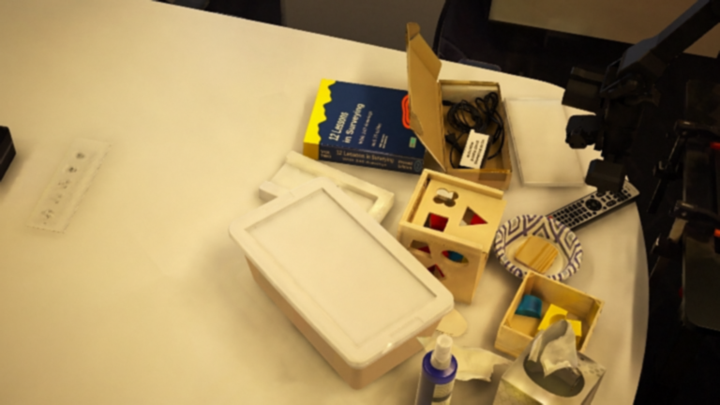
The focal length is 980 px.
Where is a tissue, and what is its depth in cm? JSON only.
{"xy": [558, 344], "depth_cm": 137.3}
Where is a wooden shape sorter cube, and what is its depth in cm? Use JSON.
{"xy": [480, 244], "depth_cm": 155.0}
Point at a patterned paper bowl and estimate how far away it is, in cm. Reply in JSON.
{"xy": [506, 232], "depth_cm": 170.5}
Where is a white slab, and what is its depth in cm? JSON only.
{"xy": [533, 149], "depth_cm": 188.2}
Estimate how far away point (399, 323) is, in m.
1.444
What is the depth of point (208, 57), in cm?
203.9
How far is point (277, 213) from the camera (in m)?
1.588
